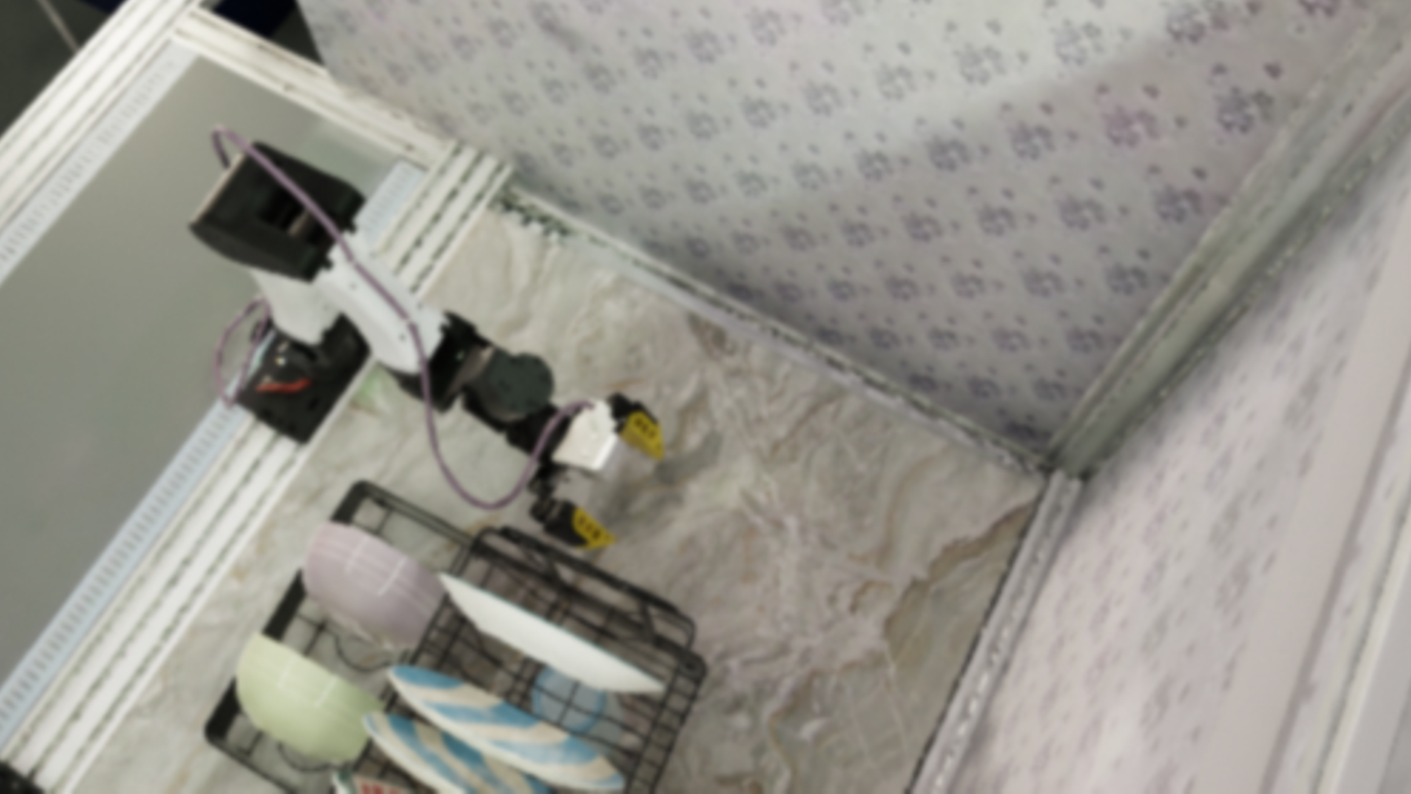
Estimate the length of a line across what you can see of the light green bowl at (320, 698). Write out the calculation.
Physical size ≈ 7.6 cm
Edges: (281, 739), (321, 667)
Size in the image = √((321 − 281)² + (739 − 667)²) = 82 px
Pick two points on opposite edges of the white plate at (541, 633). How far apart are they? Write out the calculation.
Physical size ≈ 16.7 cm
Edges: (450, 594), (644, 691)
Size in the image = √((644 − 450)² + (691 − 594)²) = 217 px
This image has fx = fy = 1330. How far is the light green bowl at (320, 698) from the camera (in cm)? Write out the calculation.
Depth = focal length × physical size ÷ size in the image = 1330 × 7.6 ÷ 82 = 123.3 cm
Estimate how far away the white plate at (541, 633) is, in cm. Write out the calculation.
Depth = focal length × physical size ÷ size in the image = 1330 × 16.7 ÷ 217 = 102.4 cm
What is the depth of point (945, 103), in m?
1.057
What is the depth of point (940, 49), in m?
1.007
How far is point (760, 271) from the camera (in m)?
1.481
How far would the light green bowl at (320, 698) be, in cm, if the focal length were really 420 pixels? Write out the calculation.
Depth = focal length × physical size ÷ size in the image = 420 × 7.6 ÷ 82 = 38.9 cm
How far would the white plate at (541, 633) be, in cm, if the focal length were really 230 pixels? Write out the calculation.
Depth = focal length × physical size ÷ size in the image = 230 × 16.7 ÷ 217 = 17.7 cm
